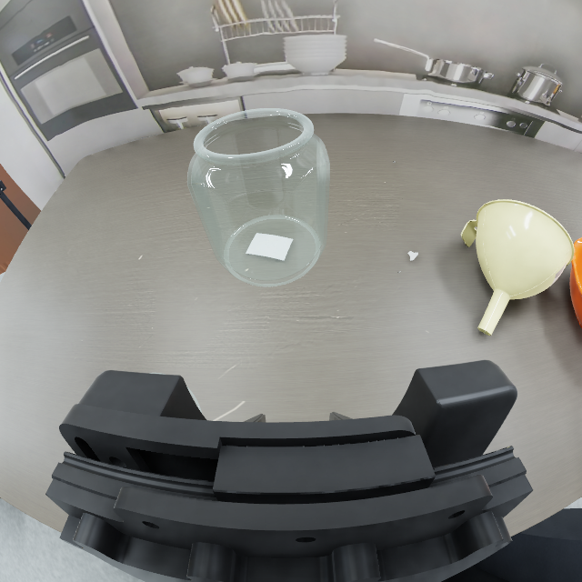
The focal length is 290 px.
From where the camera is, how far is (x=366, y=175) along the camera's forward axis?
38.7cm

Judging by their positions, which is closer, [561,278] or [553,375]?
[553,375]

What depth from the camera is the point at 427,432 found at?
0.045 m

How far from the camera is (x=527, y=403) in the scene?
0.649 feet

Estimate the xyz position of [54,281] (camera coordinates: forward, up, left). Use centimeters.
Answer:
(31.9, 1.3, 33.4)

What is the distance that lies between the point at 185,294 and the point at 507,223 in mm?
322

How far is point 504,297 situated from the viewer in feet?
0.745

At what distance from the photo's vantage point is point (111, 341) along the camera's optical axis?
264 millimetres

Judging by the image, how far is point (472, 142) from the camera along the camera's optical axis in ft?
1.506

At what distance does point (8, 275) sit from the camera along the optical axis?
33.9 centimetres

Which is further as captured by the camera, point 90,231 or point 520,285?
point 90,231

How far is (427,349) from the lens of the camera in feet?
0.789

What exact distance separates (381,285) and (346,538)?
0.890 feet

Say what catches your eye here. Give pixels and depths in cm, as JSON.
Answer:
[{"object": "clear glass jar", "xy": [266, 237], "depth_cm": 22.5}, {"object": "funnel", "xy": [515, 229], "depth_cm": 20.2}]

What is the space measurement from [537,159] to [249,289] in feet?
2.211

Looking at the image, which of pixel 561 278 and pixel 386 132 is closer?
pixel 561 278

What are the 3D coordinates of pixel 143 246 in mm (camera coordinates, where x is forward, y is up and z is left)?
(337, 56, 187)

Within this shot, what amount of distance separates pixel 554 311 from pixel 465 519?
1.175ft
